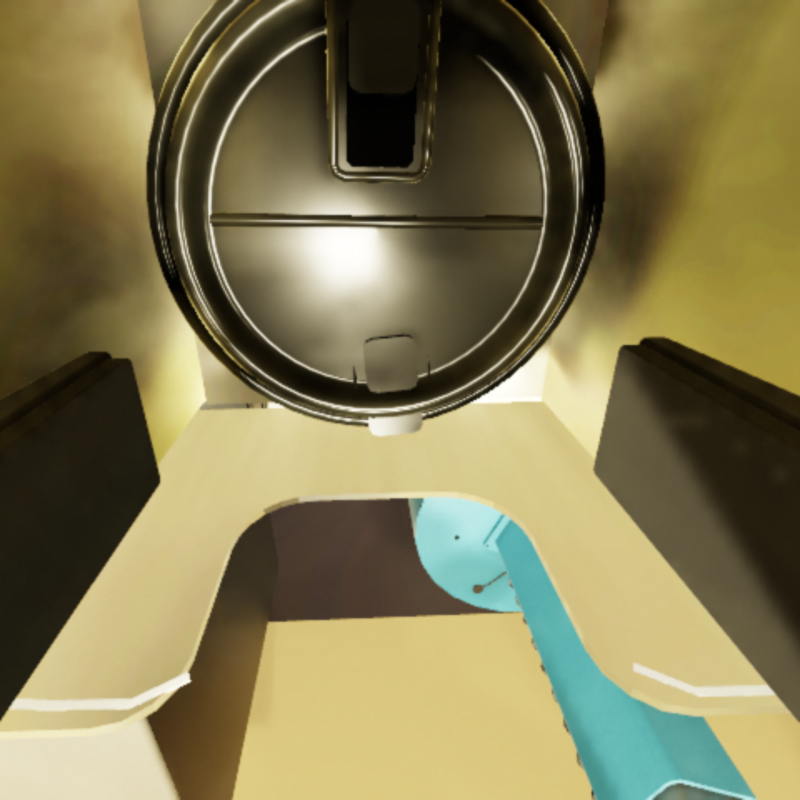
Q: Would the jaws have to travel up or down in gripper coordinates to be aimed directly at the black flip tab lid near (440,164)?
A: Up.
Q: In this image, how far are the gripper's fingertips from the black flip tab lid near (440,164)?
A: 1.9 inches.
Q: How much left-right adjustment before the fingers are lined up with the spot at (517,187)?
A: 1.0 inches right.
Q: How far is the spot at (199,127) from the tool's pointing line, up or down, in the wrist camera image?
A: 1.7 inches up.
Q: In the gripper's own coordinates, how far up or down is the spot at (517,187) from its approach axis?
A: 1.3 inches up.
